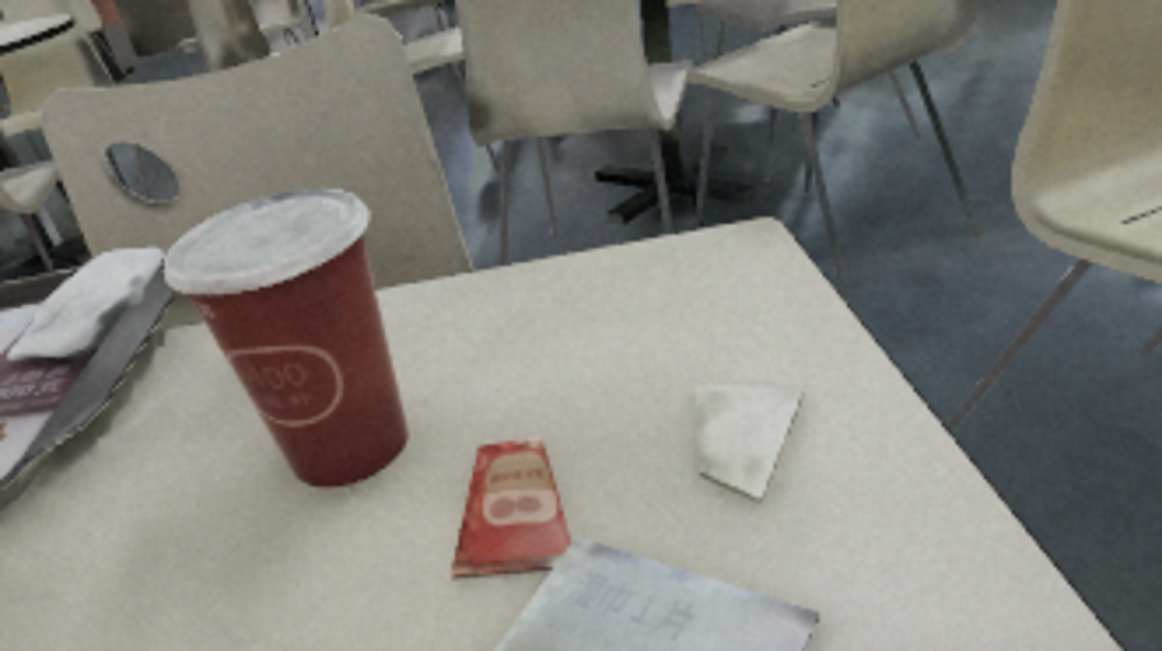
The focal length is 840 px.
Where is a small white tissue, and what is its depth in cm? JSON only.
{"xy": [750, 446], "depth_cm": 36.5}
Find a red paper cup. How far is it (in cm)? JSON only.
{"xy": [330, 397], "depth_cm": 37.5}
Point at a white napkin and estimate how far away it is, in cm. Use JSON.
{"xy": [92, 295], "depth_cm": 57.1}
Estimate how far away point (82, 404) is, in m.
0.483
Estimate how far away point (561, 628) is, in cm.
30.2
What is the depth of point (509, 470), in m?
0.384
